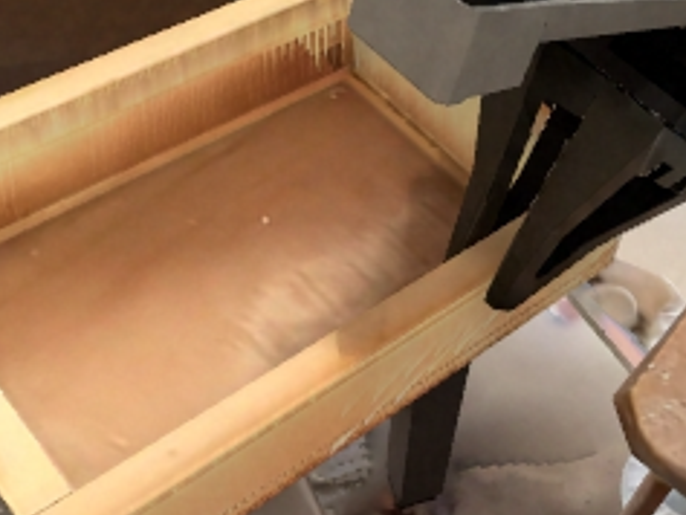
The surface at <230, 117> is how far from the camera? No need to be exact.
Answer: 38 cm
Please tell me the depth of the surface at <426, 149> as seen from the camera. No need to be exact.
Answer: 37 cm
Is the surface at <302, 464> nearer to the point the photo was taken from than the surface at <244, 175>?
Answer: yep
